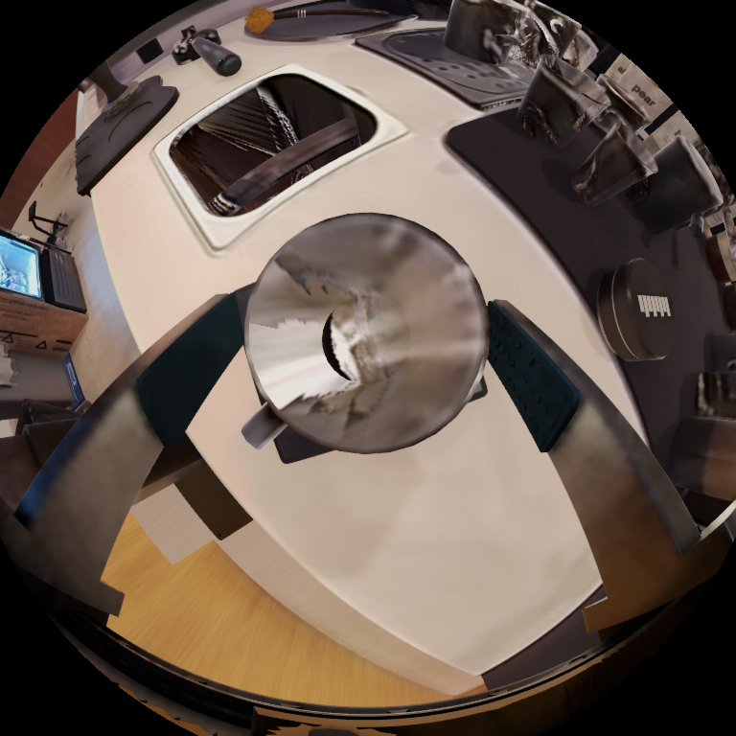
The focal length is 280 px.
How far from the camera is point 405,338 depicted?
4.21 inches

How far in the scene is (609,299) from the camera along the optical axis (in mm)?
122

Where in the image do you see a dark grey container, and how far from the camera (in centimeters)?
[646,218], 13.4 centimeters

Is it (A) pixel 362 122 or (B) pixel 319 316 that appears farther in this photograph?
(A) pixel 362 122

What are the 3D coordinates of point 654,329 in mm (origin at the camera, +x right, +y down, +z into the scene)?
(174, -24, 104)

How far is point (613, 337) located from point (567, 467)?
14.1 cm

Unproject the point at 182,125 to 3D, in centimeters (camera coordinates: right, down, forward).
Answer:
(-16.5, -21.6, 14.0)

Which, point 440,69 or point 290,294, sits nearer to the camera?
point 290,294

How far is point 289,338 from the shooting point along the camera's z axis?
0.297ft

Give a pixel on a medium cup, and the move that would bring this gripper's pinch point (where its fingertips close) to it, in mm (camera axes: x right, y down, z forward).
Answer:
(543,112), offset (132, -171, 20)

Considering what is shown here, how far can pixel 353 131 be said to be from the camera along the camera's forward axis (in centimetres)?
16.7

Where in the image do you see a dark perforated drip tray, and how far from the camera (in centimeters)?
(497, 80), 14.4 centimeters

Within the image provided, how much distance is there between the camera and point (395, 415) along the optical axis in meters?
0.087

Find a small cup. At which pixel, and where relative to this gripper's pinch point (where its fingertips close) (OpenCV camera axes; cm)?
[603, 168], offset (15.8, -11.5, 0.9)

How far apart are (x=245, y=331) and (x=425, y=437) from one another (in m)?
0.059

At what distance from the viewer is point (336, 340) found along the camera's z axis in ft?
0.350

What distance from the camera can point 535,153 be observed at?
0.140m

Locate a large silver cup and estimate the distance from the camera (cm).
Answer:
[327, 308], 10.4 cm

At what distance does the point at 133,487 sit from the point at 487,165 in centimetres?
22.7

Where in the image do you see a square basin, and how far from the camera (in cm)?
[260,139], 21.2 cm

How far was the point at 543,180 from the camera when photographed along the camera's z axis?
0.140 m

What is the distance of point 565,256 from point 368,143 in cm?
14.7

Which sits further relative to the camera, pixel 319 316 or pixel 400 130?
pixel 400 130
